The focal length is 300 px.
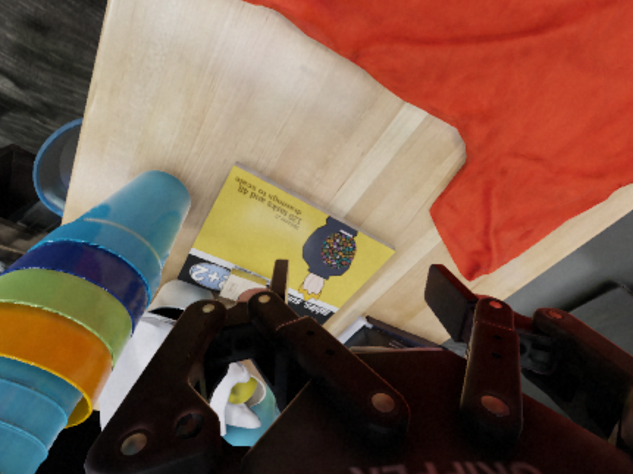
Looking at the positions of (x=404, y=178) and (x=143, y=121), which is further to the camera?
(x=404, y=178)

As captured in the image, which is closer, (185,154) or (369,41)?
(369,41)

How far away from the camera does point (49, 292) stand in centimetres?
17.4

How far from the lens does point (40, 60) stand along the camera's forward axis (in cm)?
114.0

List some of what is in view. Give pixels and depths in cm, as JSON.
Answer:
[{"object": "yellow book", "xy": [248, 225], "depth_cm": 36.7}, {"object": "green plastic tumbler", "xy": [96, 313], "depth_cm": 18.5}, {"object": "navy plastic tumbler", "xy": [69, 251], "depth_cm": 20.0}, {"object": "orange cup", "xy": [13, 332], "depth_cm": 15.3}]

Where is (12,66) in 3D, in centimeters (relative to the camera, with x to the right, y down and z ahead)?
(-114.5, -64.3, 114.9)

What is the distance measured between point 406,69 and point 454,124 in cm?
8.0

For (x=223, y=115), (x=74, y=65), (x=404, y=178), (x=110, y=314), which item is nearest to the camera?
(x=110, y=314)

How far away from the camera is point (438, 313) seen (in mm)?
147

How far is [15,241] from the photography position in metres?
1.112

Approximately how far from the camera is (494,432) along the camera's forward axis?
0.062m

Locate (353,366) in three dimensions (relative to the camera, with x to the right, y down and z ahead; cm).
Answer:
(0.9, 3.2, 7.5)

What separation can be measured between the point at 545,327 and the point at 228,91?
30.2 centimetres

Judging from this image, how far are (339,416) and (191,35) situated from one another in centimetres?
31.4

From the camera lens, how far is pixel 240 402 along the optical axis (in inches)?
14.86

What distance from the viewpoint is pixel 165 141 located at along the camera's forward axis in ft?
1.044

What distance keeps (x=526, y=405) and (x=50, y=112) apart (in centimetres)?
172.7

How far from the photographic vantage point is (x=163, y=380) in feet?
0.239
